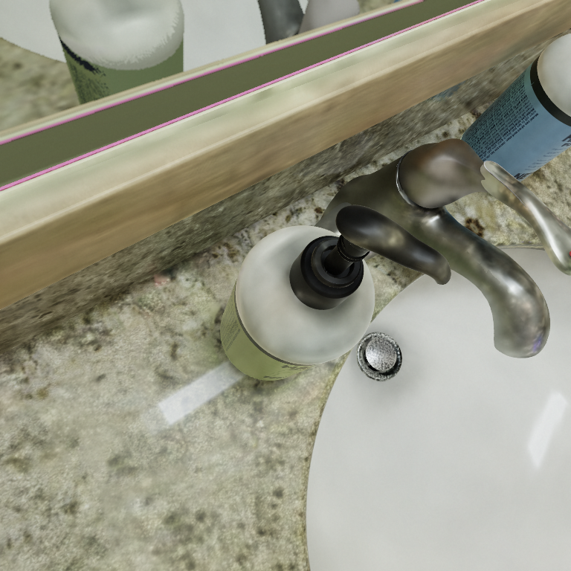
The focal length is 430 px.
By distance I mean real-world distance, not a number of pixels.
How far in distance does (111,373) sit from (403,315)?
345mm

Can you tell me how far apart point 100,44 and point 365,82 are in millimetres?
131

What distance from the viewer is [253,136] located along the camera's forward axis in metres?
0.195

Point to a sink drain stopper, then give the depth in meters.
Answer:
(378,355), 0.482 meters

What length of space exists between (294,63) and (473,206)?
0.251 metres

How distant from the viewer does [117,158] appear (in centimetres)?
16.5

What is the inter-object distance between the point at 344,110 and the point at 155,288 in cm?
17.0

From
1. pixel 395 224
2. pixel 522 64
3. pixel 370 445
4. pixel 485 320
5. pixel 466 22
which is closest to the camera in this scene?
pixel 395 224

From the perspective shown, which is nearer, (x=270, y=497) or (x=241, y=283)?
(x=241, y=283)

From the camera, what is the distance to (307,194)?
0.346 metres

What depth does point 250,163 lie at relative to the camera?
0.219 meters

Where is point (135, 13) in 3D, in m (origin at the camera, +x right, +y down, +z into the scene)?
(-0.045, -0.082, 0.129)

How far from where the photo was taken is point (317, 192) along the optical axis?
1.159 ft

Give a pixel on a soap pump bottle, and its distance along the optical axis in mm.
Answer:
(289, 341), 185 mm

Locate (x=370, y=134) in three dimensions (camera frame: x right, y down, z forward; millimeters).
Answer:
(61, -108, 308)

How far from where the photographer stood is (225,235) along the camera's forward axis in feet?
1.039

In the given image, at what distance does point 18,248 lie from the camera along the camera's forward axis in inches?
6.39

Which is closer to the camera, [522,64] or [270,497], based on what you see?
[270,497]

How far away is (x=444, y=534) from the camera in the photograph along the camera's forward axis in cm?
42.7

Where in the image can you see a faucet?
(432, 166)
